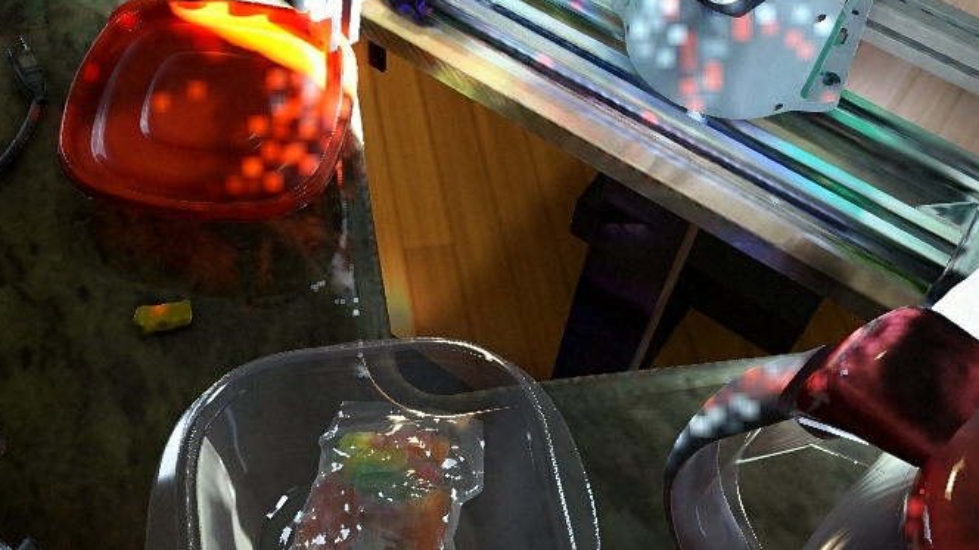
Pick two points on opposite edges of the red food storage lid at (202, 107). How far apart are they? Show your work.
Real span ≈ 15.9 cm
Edges: (71, 86), (347, 132)
Span in the image = sqrt((347 - 71)^2 + (132 - 86)^2) = 280 px
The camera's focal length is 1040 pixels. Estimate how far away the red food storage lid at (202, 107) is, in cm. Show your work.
Distance from the camera = focal length * real span / span in the image = 1040 * 15.9 / 280 = 59.1 cm
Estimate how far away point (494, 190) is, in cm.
176.2
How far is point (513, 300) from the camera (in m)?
1.636
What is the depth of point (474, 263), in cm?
167.4
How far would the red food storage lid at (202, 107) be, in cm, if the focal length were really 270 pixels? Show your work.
Distance from the camera = focal length * real span / span in the image = 270 * 15.9 / 280 = 15.3 cm
